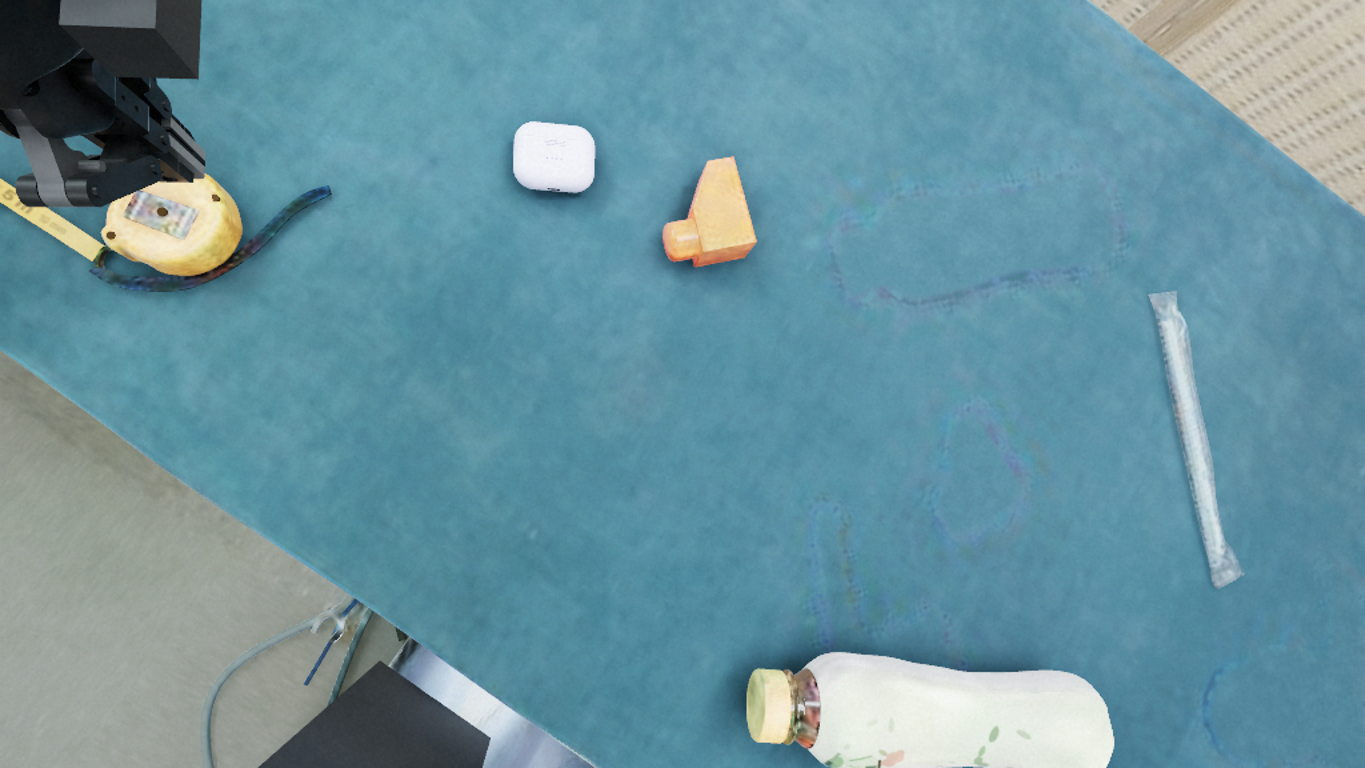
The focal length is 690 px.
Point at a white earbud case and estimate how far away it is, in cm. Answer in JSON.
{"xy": [563, 171], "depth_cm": 45.5}
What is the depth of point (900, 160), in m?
0.527
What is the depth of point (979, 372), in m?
0.508
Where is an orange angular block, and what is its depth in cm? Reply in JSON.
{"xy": [709, 220], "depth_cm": 45.8}
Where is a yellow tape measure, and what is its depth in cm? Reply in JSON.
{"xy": [172, 227], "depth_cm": 39.6}
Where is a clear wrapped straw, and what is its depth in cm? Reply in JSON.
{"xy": [1181, 370], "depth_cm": 52.6}
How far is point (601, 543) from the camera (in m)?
0.441
